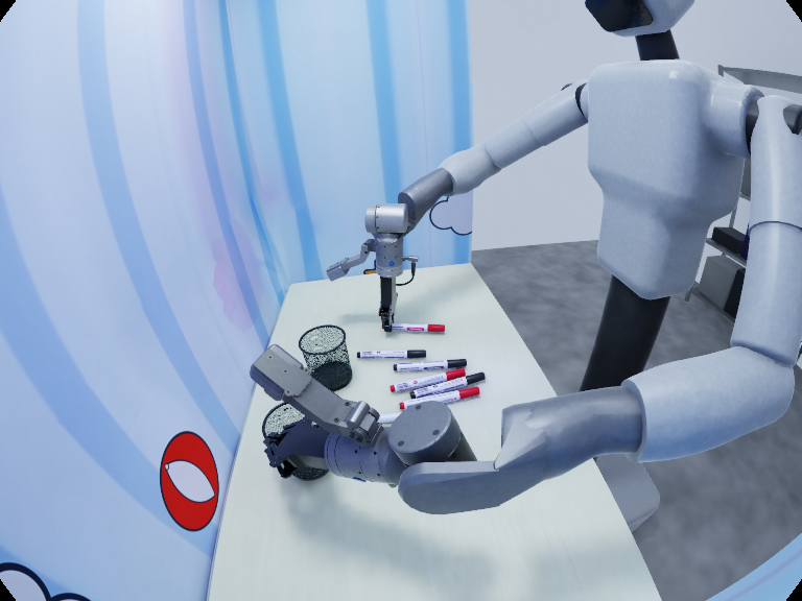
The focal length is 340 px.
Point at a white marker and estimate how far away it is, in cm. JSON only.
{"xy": [411, 384], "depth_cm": 61.2}
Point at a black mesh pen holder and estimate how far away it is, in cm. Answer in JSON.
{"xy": [333, 368], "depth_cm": 68.8}
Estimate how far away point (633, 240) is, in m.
0.447
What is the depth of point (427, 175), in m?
0.676
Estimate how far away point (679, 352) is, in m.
1.547
